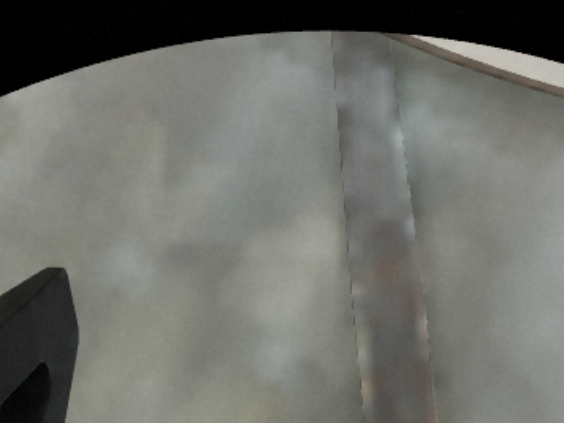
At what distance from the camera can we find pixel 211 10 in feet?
0.06

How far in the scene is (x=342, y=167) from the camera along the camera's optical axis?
0.642ft

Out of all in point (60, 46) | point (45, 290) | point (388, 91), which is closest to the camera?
point (60, 46)

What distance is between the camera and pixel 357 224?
0.646ft

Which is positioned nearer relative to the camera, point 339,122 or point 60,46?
point 60,46

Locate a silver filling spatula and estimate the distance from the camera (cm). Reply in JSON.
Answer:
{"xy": [371, 205], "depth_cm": 19.6}

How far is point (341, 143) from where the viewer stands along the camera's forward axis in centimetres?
19.5

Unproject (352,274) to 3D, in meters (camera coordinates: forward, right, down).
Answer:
(0.199, 0.016, 0.014)

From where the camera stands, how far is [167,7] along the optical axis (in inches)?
0.71

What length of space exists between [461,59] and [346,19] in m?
0.15

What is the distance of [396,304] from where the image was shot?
19.9cm

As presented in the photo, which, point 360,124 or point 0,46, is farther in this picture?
point 360,124

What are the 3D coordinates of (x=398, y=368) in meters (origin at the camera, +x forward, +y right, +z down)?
(0.201, 0.026, 0.035)

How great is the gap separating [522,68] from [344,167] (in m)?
0.05

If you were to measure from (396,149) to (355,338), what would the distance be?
43mm

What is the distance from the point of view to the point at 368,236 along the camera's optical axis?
0.20 m

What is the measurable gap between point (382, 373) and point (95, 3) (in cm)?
18.9

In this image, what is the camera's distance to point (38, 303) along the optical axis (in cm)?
12.3
